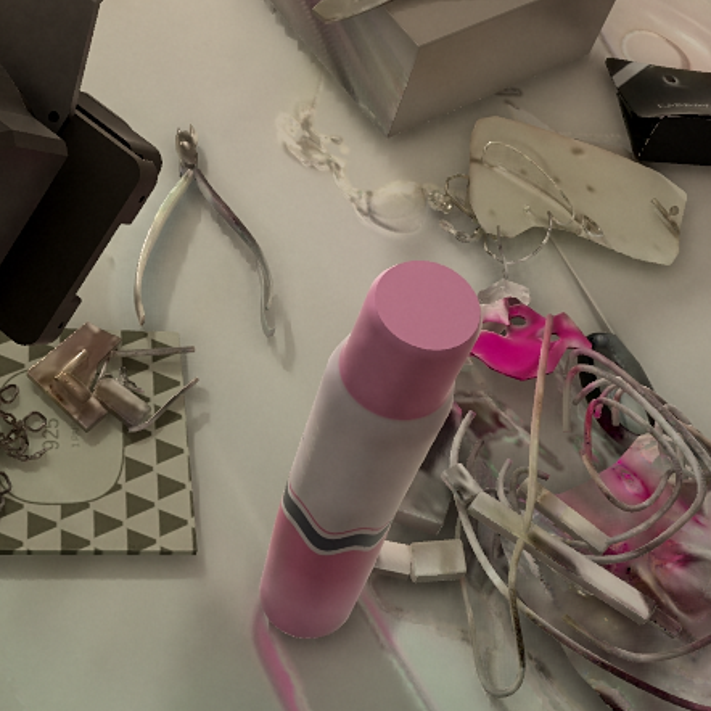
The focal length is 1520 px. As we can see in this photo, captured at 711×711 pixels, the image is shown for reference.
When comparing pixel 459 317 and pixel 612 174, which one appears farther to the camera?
pixel 612 174

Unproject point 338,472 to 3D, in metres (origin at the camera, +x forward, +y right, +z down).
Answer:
(0.437, -0.005, 0.034)

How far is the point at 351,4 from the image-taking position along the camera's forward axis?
620 millimetres

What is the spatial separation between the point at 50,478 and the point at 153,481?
0.037m

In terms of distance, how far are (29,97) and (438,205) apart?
0.247m

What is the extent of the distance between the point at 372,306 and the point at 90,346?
20.3cm

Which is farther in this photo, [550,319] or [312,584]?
[550,319]

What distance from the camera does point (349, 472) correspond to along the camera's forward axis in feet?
1.425

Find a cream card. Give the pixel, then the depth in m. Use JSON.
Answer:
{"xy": [554, 168], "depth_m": 0.659}

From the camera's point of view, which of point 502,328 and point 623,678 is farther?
point 502,328

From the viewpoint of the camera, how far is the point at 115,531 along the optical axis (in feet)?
1.735

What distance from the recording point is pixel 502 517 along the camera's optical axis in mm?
541

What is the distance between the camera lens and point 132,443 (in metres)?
0.550

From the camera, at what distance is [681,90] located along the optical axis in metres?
0.712

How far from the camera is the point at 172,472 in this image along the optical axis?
54.7cm

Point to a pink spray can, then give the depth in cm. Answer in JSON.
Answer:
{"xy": [377, 367], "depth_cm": 39.7}

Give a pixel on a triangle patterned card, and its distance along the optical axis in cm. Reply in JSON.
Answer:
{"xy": [152, 515], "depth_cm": 53.6}

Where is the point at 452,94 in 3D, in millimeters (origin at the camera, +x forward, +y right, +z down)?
(669, 42, -114)

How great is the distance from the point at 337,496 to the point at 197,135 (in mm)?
239

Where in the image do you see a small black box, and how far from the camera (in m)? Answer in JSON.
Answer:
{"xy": [689, 102], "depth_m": 0.703}

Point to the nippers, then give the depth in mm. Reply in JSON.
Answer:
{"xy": [190, 163], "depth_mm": 625}

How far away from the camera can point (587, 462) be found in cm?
55.8
